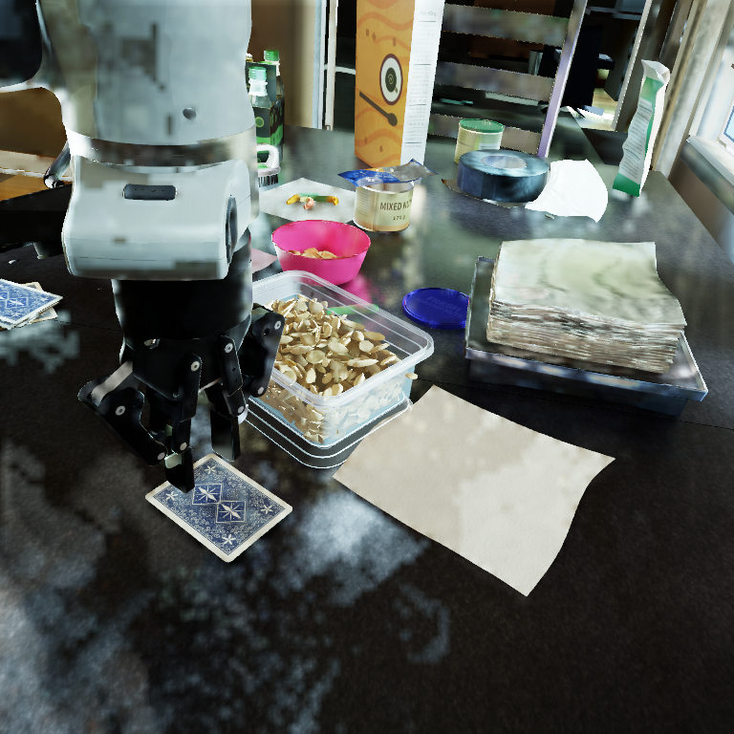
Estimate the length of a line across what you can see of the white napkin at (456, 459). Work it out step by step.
Real size ~ 16.1 cm
Opposite edges: (396, 423), (569, 526)
Size in the image = sqrt((569 - 396)**2 + (526 - 423)**2) = 201 px
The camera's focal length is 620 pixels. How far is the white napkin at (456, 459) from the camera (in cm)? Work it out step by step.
Distance from the camera = focal length * real size / size in the image = 620 * 16.1 / 201 = 49.7 cm
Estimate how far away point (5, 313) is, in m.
0.620
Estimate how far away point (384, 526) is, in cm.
44.4
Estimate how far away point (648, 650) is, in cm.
37.9
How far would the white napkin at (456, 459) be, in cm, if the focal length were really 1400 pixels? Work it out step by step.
Distance from the camera = focal length * real size / size in the image = 1400 * 16.1 / 201 = 112.1 cm
